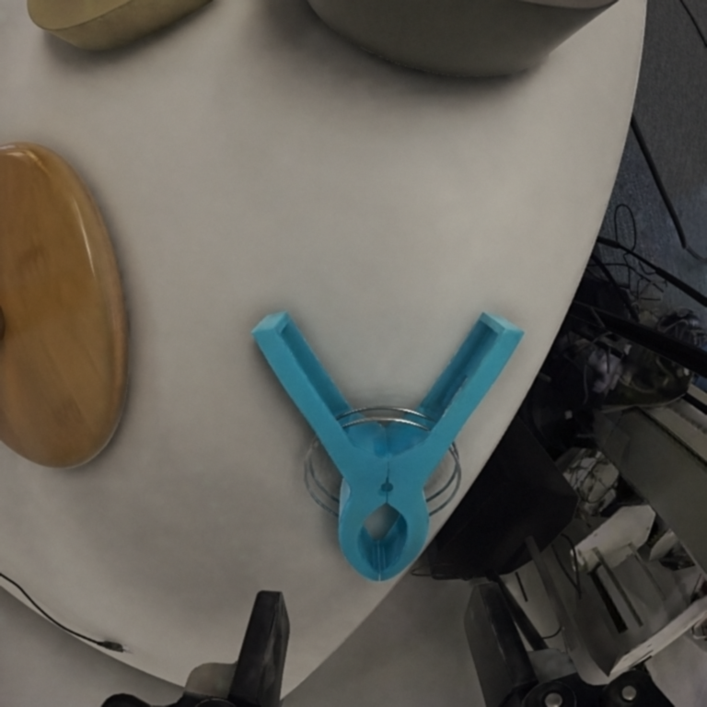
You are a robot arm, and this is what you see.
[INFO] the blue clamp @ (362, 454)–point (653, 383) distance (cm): 68.0
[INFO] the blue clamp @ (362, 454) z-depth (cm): 11.0
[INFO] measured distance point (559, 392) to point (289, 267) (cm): 94.4
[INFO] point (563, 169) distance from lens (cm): 9.8
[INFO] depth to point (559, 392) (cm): 84.4
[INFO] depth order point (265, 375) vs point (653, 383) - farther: point (653, 383)
